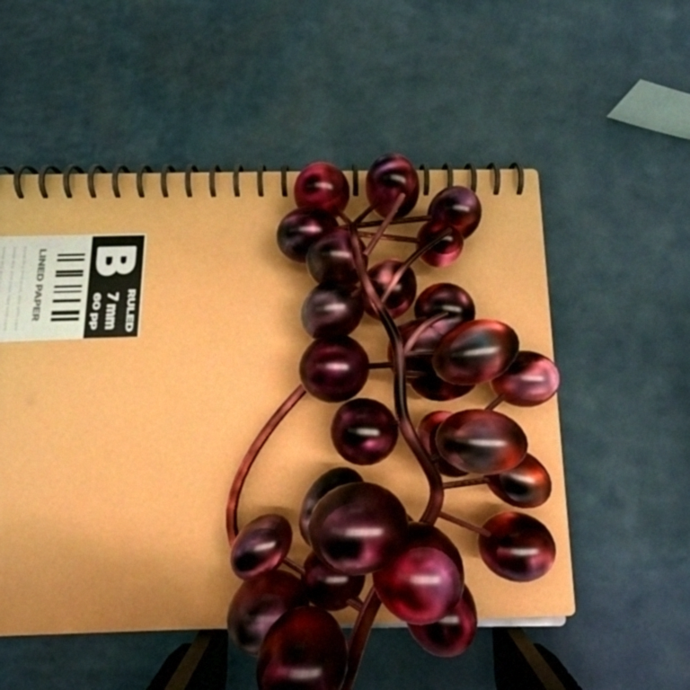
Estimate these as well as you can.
(1) What is the distance between the camera and the small pale strip @ (662, 113)?
Solution: 13.3cm
(2) Which one is farther, camera-wise: pixel (283, 654) or pixel (470, 279)?
Solution: pixel (470, 279)
(3) What's the spatial distance between the small pale strip @ (662, 113) and pixel (75, 349)?
Solution: 22.9cm
